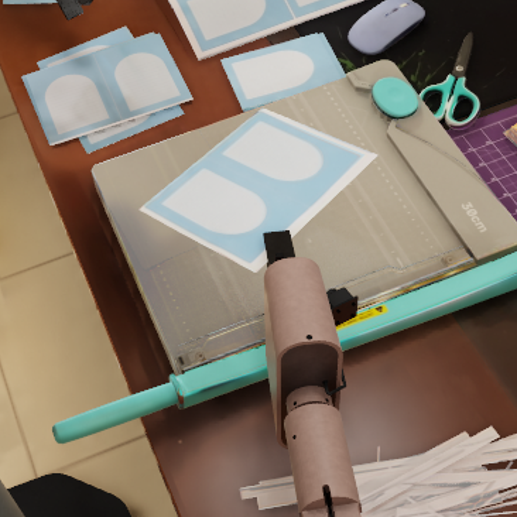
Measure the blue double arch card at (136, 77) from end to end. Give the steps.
Physical span ≈ 9.7 cm
Opposite edges: (107, 87), (174, 65)
Span in pixels = √((174 − 107)² + (87 − 65)²) = 71 px
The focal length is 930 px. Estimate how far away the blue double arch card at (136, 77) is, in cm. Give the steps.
Distance = focal length × physical span / span in pixels = 930 × 9.7 / 71 = 127.1 cm
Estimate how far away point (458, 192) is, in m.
1.048
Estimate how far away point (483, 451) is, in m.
0.912
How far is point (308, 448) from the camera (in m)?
0.720
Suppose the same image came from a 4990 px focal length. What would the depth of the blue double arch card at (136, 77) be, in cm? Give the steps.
Distance = focal length × physical span / span in pixels = 4990 × 9.7 / 71 = 681.7 cm
